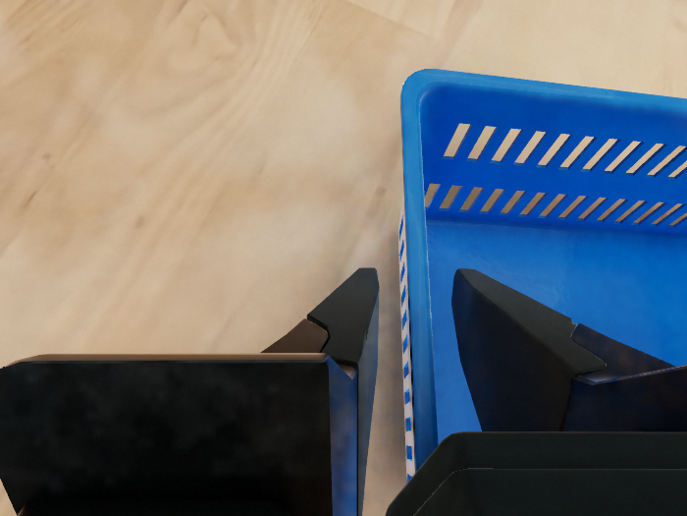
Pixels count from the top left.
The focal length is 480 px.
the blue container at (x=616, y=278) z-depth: 6.4 in.
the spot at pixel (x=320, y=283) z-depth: 6.0 in.
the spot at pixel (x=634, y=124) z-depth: 4.8 in.
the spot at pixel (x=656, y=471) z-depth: 0.8 in.
